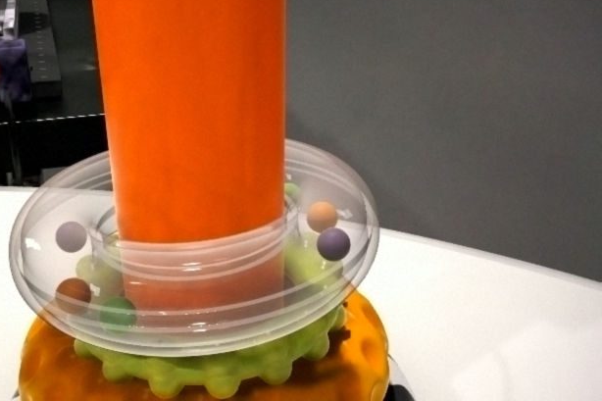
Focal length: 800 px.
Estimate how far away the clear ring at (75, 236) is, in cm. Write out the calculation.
True size ≈ 7.6 cm
Opposite edges: (8, 262), (379, 238)
Apparent size = √((379 − 8)² + (262 − 238)²) = 372 px
Distance from the camera = focal length × true size / apparent size = 800 × 7.6 / 372 = 16.3 cm
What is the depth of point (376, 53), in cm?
160.4
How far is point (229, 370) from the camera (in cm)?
16.0
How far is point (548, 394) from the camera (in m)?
0.233
